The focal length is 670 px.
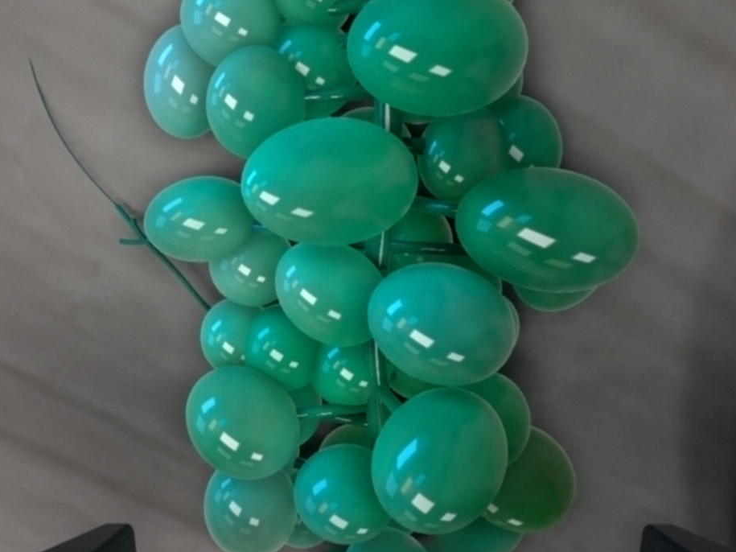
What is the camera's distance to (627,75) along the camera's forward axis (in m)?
0.107

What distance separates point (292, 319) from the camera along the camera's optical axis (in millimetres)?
93

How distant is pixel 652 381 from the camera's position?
0.414ft

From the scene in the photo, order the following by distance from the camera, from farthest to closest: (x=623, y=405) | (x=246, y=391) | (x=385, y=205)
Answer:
(x=623, y=405), (x=246, y=391), (x=385, y=205)

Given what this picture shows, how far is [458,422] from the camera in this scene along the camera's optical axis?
84 millimetres

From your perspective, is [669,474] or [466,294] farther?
[669,474]

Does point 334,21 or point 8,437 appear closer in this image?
point 334,21

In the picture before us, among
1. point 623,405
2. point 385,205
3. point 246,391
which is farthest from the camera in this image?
point 623,405

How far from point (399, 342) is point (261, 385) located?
1.19 inches

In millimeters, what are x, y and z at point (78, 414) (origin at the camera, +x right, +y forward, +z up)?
(-56, 128, -27)

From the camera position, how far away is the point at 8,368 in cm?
12.5

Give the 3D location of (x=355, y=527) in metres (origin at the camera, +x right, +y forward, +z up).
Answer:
(-0.002, 0.098, -0.037)

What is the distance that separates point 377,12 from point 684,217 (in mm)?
71

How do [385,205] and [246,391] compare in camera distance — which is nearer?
[385,205]

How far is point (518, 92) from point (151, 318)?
7.4cm

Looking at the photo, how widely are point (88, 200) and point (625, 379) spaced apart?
102 millimetres

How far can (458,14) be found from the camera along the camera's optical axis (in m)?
0.070

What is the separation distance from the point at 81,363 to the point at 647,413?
0.108 m

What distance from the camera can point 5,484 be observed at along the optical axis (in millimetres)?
134

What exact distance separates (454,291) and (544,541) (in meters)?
0.084

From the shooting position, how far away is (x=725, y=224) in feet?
0.379

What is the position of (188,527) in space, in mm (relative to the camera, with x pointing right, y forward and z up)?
(-37, 138, -52)

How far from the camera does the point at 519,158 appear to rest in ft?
0.314
